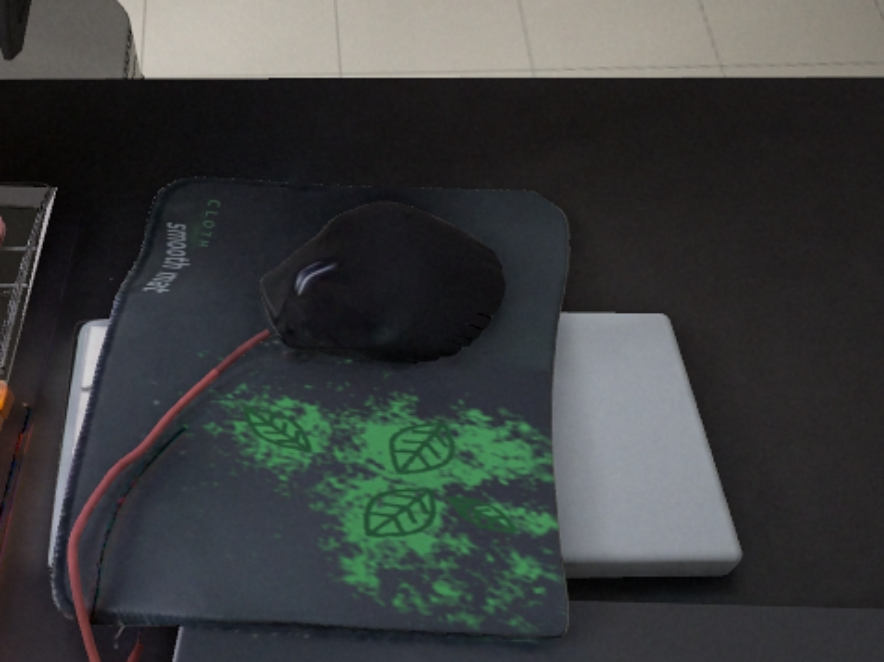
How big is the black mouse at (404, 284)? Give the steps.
Real size ≈ 10.8 cm
Edge pixels: (276, 268), (503, 297)
Size in the image = √((503 − 276)² + (297 − 268)²) = 229 px
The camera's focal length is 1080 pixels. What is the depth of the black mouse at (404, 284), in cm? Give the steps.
Distance = focal length × real size / size in the image = 1080 × 10.8 / 229 = 50.9 cm
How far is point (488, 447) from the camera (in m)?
0.459
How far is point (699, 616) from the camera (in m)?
0.432
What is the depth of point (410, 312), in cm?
47.4
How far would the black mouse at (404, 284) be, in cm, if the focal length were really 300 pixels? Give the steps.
Distance = focal length × real size / size in the image = 300 × 10.8 / 229 = 14.1 cm
